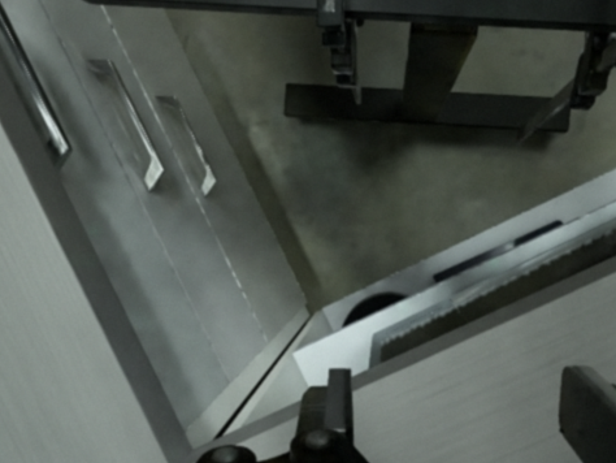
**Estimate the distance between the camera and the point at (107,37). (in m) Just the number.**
0.783

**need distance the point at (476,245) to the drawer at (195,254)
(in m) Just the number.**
0.634

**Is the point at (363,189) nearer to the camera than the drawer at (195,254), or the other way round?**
drawer at (195,254)

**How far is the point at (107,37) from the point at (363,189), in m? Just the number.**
0.657

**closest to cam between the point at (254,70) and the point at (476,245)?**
point at (476,245)

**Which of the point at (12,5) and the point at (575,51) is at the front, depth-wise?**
point at (12,5)

